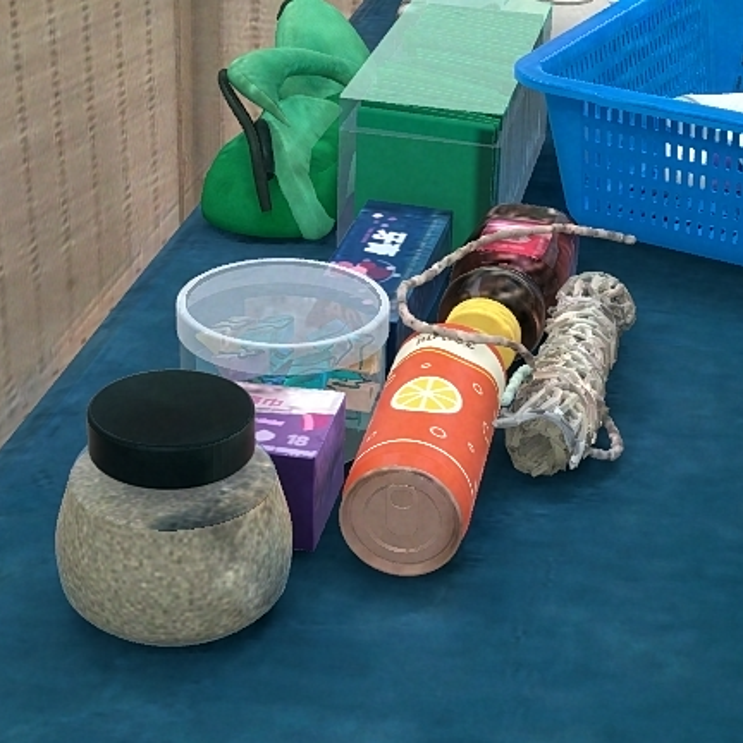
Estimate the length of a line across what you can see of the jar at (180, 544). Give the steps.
Real size ≈ 9.4 cm
Edge pixels: (55, 548), (292, 541)
Apparent size = √((292 - 55)² + (548 - 541)²) = 237 px
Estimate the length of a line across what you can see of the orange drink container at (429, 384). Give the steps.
Real size ≈ 5.5 cm
Edge pixels: (363, 438), (483, 470)
Apparent size = √((483 - 363)² + (470 - 438)²) = 124 px
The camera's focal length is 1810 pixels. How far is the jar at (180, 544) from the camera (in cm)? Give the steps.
Depth = focal length × real size / apparent size = 1810 × 9.4 / 237 = 71.8 cm
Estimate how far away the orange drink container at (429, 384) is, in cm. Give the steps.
Depth = focal length × real size / apparent size = 1810 × 5.5 / 124 = 80.3 cm
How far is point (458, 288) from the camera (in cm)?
94.0
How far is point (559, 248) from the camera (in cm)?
98.4
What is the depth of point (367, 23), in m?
1.51
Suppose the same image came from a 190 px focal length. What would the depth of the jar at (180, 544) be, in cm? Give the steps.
Depth = focal length × real size / apparent size = 190 × 9.4 / 237 = 7.5 cm
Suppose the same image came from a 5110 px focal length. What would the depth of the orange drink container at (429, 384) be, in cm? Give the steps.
Depth = focal length × real size / apparent size = 5110 × 5.5 / 124 = 226.7 cm
